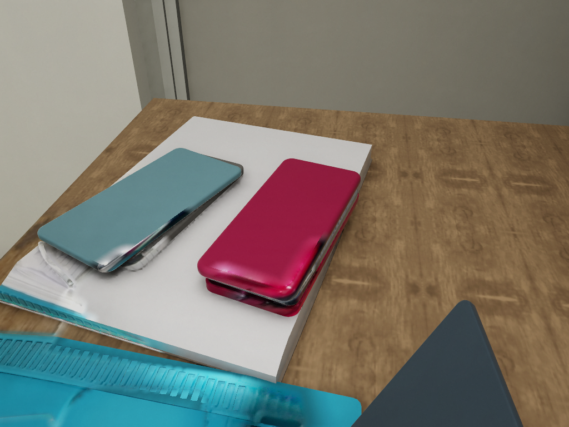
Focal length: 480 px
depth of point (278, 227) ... 34.0 cm.
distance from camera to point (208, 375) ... 29.1 cm.
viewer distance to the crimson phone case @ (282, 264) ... 30.9 cm.
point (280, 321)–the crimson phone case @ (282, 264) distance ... 3.6 cm.
